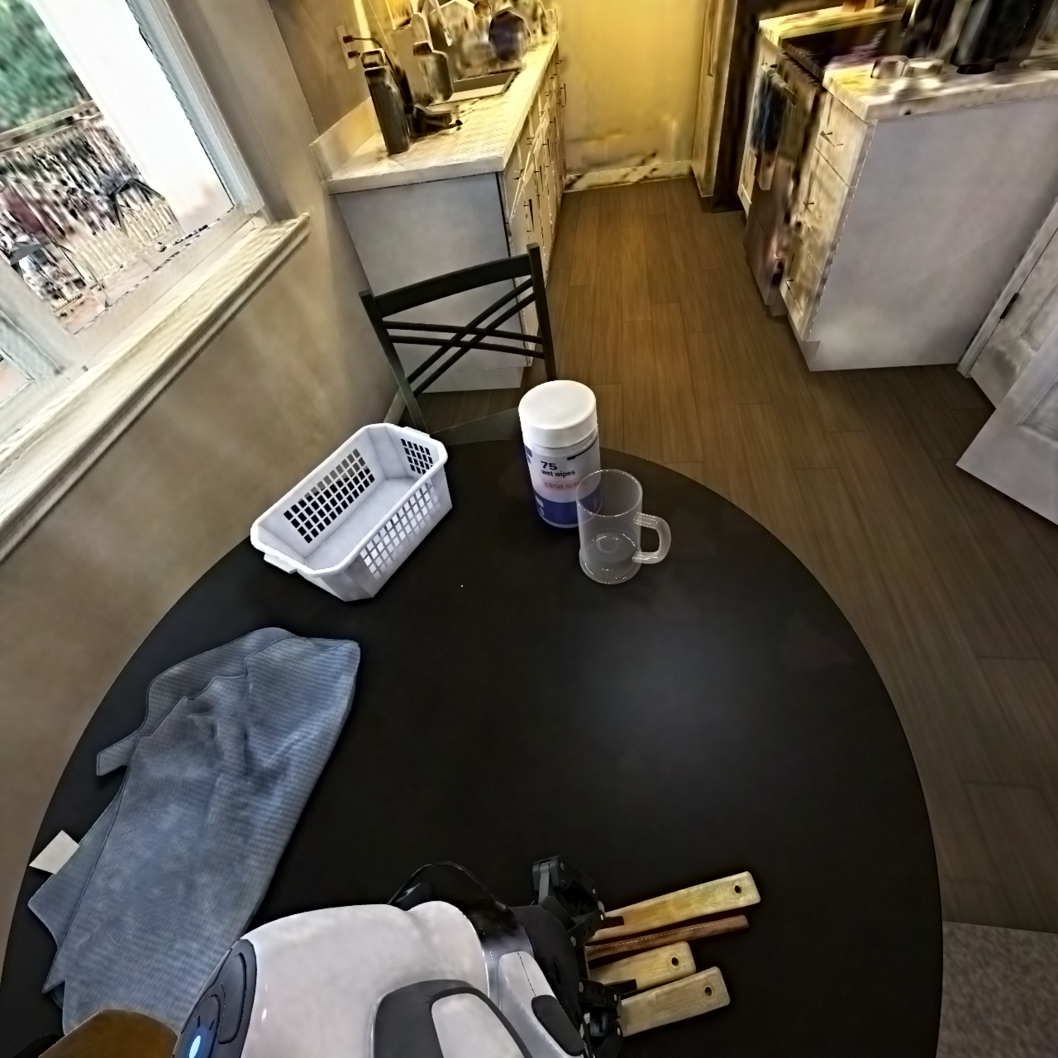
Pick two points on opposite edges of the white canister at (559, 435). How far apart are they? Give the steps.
Real size ≈ 22.7 cm
Edge pixels: (555, 381), (568, 528)
Size in the image = √((568 − 555)² + (528 − 381)²) = 148 px
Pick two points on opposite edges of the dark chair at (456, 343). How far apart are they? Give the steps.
Real size ≈ 44.0 cm
Edge pixels: (389, 363), (549, 318)
Size in the image = √((549 − 389)² + (363 − 318)²) = 166 px
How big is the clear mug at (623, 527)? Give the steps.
Real size ≈ 16.1 cm
Edge pixels: (620, 470), (627, 580)
Size in the image = √((627 − 620)² + (580 − 470)²) = 110 px
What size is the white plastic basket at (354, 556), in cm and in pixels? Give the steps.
Real size ≈ 29.8 cm
Edge pixels: (299, 573), (433, 439)
Size in the image = √((433 − 299)² + (573 − 439)²) = 190 px
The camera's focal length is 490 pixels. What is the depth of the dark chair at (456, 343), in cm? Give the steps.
Distance from the camera = focal length × real size ÷ size in the image = 490 × 44.0 ÷ 166 = 129.9 cm
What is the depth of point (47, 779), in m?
0.895
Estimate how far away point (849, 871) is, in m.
0.479
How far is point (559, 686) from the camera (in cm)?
63.5
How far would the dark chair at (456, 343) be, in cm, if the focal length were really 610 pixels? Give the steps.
Distance from the camera = focal length × real size ÷ size in the image = 610 × 44.0 ÷ 166 = 161.7 cm
